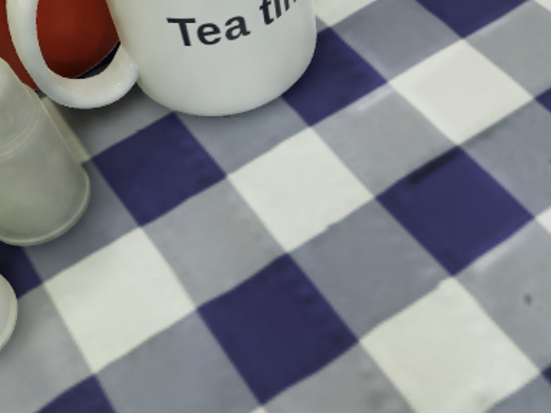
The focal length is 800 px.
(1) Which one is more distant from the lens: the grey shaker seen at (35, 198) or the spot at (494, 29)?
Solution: It would be the spot at (494, 29).
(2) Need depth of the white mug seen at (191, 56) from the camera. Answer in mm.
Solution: About 305 millimeters.
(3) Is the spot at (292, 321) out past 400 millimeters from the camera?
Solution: No
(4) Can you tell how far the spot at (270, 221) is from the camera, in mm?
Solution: 305 millimeters.
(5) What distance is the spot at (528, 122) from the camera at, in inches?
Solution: Estimated at 12.5 inches.
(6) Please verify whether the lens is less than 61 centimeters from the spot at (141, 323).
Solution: Yes
